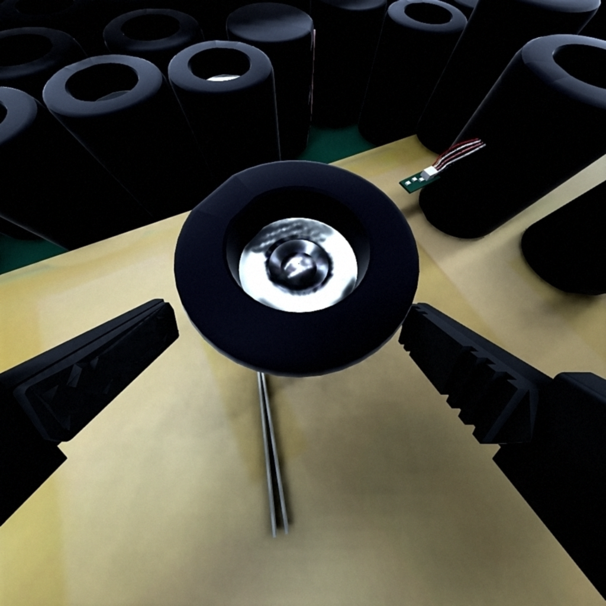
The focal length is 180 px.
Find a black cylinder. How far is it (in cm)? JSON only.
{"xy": [91, 91], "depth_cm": 15.5}
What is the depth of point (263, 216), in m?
0.080
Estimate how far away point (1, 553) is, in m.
0.112
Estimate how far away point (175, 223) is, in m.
0.193
